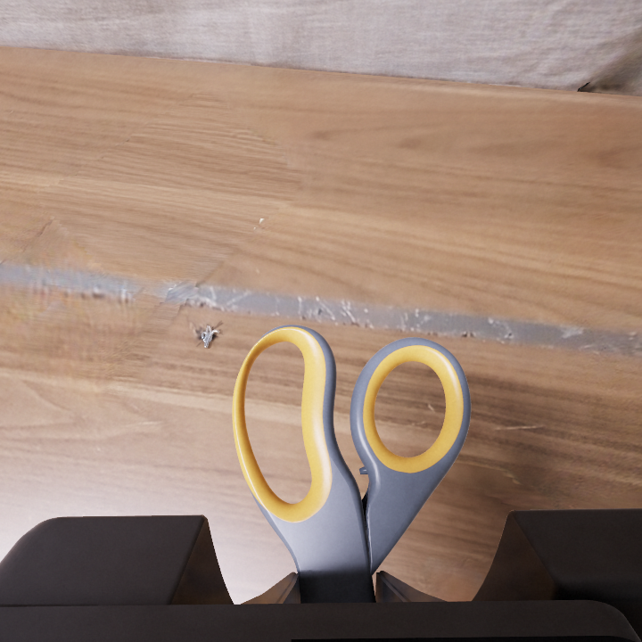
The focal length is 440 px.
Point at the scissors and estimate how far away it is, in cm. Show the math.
Pixel: (328, 539)
Endpoints: (238, 457), (442, 478)
Size in pixels = √((442 - 238)² + (478 - 457)²) = 205 px
Real size ≈ 7.0 cm
Distance from the camera = focal length × real size / size in pixels = 440 × 7.0 / 205 = 15.0 cm
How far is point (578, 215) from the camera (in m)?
0.349
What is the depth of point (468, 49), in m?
0.394
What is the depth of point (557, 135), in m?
0.385
